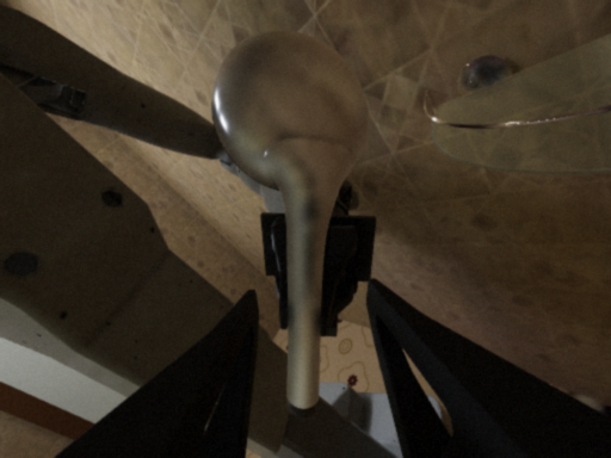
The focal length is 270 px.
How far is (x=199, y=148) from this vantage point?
653 mm

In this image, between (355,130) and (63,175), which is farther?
(63,175)

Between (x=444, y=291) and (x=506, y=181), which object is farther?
(x=444, y=291)

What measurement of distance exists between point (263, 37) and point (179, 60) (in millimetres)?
797

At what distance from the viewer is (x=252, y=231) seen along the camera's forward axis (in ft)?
4.811

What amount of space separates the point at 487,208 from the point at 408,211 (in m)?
0.177

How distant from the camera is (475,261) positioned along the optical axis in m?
0.703

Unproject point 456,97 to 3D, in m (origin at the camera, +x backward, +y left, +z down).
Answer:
(-0.448, -0.250, -0.219)

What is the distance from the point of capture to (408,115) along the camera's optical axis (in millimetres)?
514

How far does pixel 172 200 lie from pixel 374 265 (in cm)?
130.1

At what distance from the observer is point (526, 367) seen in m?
0.945

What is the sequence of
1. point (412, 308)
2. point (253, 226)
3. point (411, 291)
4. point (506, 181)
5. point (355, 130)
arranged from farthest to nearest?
point (253, 226)
point (411, 291)
point (506, 181)
point (355, 130)
point (412, 308)

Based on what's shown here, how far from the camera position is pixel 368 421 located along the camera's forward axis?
3.178 ft

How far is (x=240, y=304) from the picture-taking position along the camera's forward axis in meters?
0.098

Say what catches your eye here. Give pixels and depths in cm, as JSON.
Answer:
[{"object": "glass corner shelf", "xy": [535, 116], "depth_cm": 28.6}]

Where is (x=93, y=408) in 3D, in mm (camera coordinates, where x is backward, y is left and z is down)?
(-1368, 1073, 910)

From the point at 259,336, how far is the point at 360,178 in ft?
1.494

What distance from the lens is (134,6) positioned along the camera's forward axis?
0.704 m
